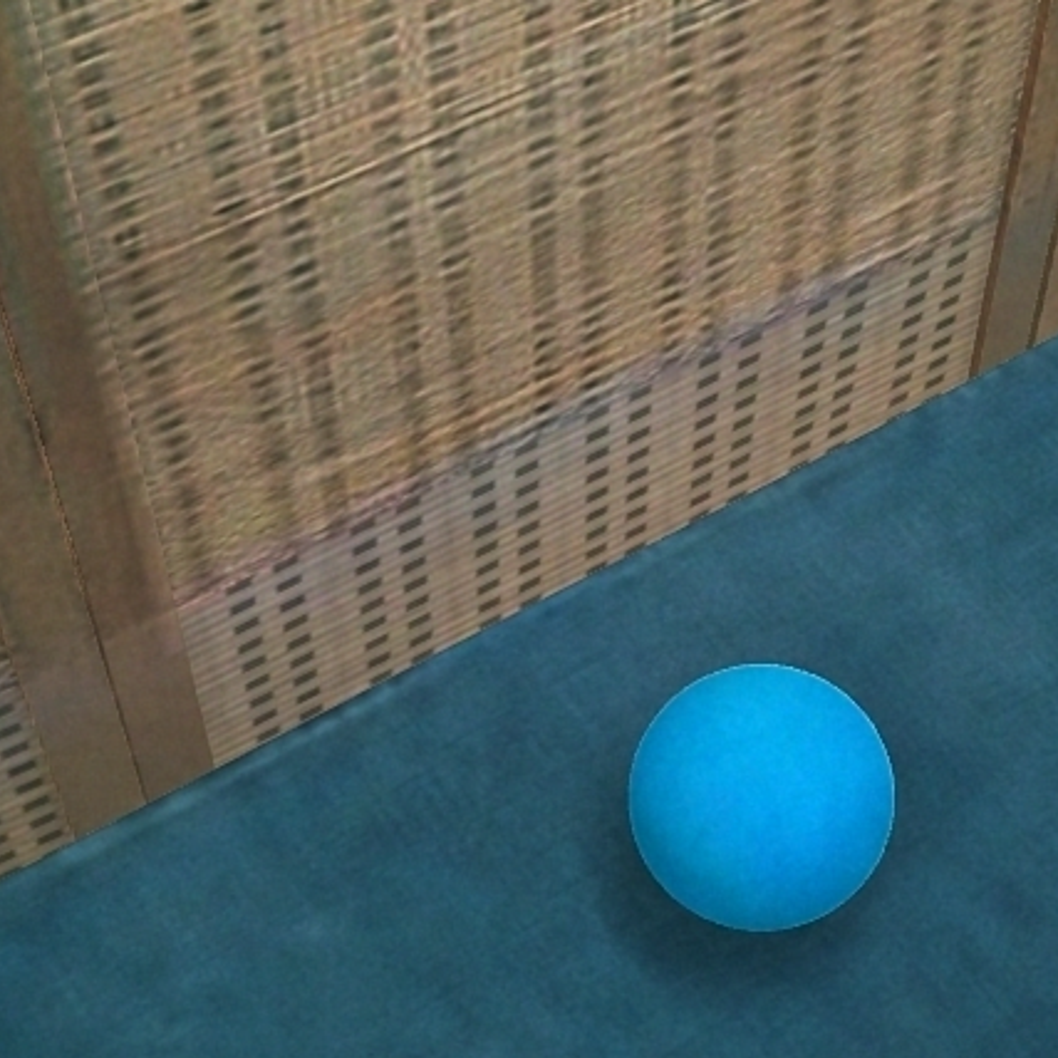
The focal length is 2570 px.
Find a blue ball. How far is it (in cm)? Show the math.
Position in the image: (761, 794)
Edge pixels: (761, 664), (761, 931)
Size in pixels = 931 - 664 = 267 px
Physical size ≈ 6.4 cm
Depth = focal length · physical size / size in pixels = 2570 · 6.4 / 267 = 61.6 cm
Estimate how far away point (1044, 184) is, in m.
1.21
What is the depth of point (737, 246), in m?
1.12
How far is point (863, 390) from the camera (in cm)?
127.7
